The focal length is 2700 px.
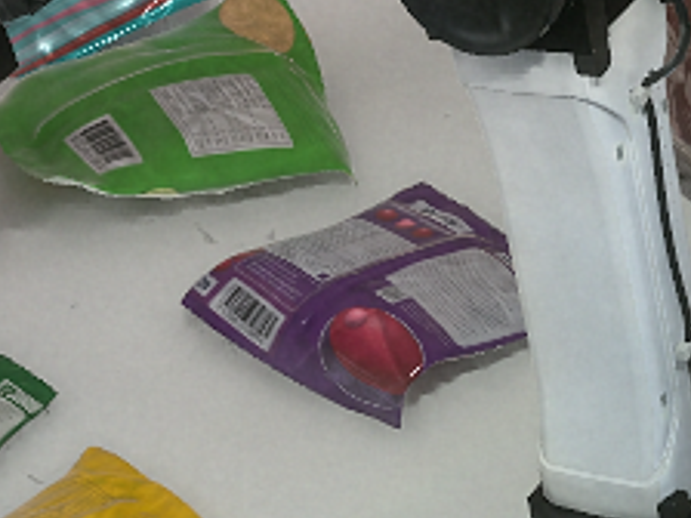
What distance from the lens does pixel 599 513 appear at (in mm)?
986

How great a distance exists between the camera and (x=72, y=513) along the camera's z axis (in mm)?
1180

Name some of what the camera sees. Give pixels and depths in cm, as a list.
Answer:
- green snack bag (242, 53): 141.0 cm
- purple snack bag (417, 260): 129.9 cm

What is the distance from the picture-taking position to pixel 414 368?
123.8 centimetres

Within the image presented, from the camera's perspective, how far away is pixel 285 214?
4.531 ft

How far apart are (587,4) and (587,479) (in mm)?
199

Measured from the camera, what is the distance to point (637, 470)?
969mm

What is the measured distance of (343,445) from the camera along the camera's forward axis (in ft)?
4.093

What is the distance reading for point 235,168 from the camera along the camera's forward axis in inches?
53.31

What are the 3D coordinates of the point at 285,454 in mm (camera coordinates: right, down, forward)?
(-28, 90, 1243)

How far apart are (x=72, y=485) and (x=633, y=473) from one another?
329mm

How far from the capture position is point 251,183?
1363mm

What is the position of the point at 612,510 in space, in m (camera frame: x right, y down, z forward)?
(0.097, 0.091, 0.982)
